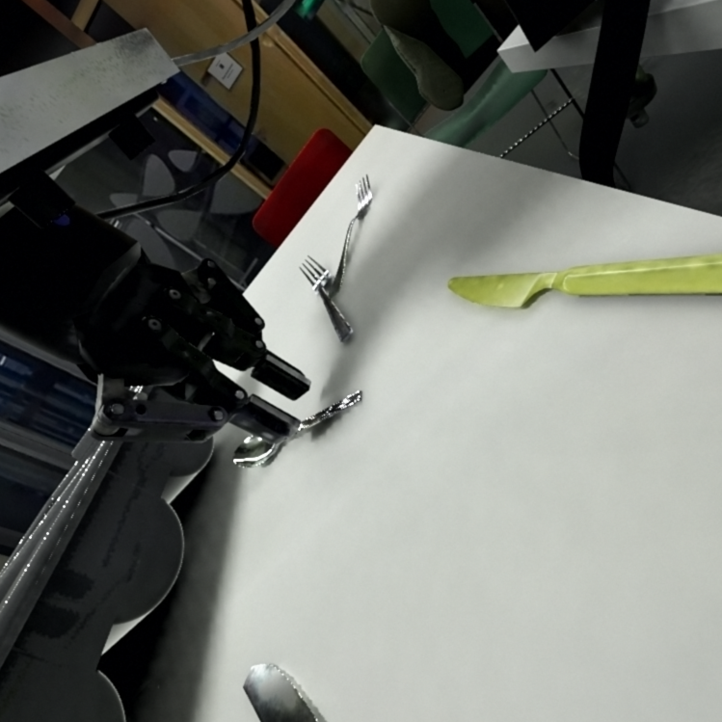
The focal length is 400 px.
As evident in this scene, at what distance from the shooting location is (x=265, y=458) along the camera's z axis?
0.30m

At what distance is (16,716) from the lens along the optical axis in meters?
0.20

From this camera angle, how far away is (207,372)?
0.716ft

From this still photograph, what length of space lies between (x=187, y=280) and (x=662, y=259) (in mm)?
243

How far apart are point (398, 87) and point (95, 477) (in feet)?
5.17

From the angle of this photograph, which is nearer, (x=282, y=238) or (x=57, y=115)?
(x=57, y=115)

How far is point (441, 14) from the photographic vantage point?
125.3cm

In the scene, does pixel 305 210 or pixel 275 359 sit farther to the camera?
pixel 305 210

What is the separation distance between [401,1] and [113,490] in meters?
1.55

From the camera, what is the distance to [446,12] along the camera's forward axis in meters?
1.24

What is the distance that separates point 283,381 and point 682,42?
277 mm

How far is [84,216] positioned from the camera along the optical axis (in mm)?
191

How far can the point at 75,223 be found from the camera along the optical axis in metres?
0.19

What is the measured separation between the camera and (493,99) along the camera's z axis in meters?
1.12

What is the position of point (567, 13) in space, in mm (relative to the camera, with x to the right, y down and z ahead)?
(120, -202, 237)

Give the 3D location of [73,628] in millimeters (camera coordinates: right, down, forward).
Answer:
(-173, 161, 238)

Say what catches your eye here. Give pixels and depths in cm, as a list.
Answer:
- silver knife [273, 699]: 16.6 cm
- silver fork [340, 278]: 40.8 cm

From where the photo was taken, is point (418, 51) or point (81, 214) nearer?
point (81, 214)
